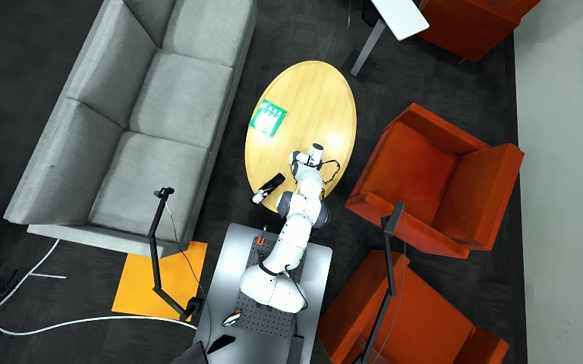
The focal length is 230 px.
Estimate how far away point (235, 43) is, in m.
1.860
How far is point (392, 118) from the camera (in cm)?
233.3
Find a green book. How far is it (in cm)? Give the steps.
Position in the image: (273, 119)
Opposite edges: (256, 112), (279, 125)
Apparent size = √((279 - 256)² + (125 - 112)²) = 26 px
Physical size ≈ 18.4 cm
Distance from the camera = focal length × physical size / apparent size = 230 × 18.4 / 26 = 162.8 cm
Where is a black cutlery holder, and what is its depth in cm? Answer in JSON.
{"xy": [278, 180], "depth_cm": 153.1}
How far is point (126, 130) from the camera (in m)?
1.652
